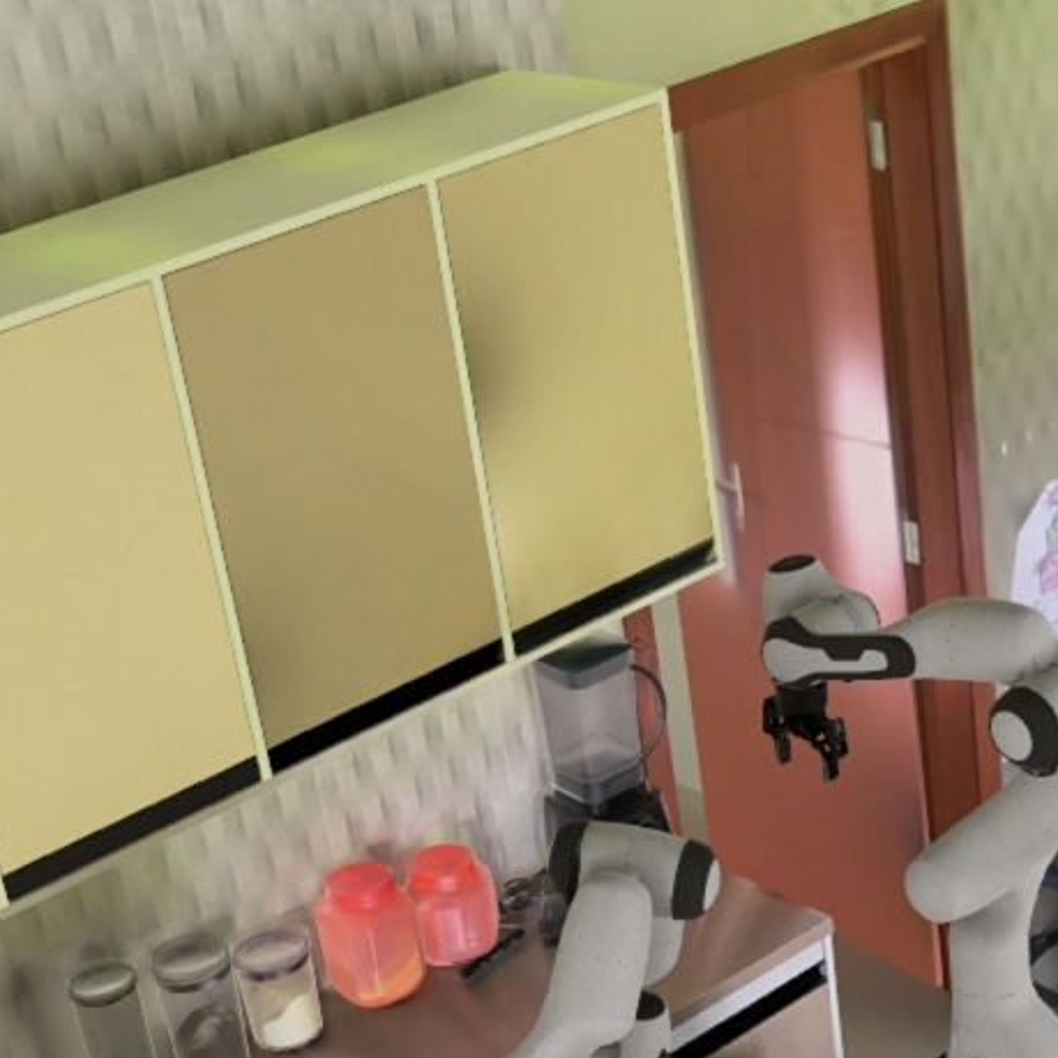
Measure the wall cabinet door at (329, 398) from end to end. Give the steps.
Actual size ~ 67.3 cm
Edges: (292, 228), (399, 711)
Size in the image = sqrt((399 - 292)**2 + (711 - 228)**2) = 495 px
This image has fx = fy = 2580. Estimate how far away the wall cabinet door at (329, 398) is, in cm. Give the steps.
Distance from the camera = focal length * actual size / size in the image = 2580 * 67.3 / 495 = 350.8 cm
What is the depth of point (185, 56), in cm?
340.5
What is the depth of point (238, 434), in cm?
322.1
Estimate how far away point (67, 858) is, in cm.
323.2
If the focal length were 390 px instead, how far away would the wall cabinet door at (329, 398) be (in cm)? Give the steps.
Distance from the camera = focal length * actual size / size in the image = 390 * 67.3 / 495 = 53.0 cm
